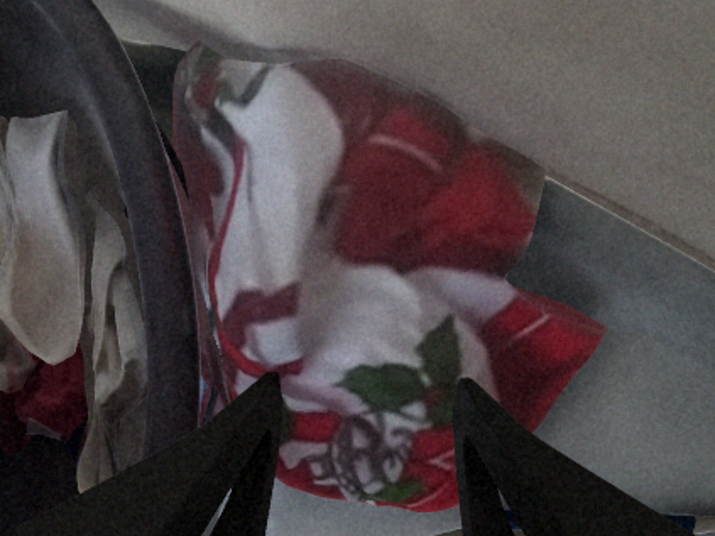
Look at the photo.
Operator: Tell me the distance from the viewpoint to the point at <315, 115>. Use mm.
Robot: 102 mm.
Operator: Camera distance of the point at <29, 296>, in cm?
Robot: 16.4 cm.
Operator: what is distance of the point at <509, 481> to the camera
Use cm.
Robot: 6.4 cm.
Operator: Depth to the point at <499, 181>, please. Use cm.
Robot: 11.6 cm.
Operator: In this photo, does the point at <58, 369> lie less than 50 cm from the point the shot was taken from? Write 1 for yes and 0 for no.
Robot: 1
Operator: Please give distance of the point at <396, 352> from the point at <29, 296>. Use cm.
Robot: 17.5 cm.
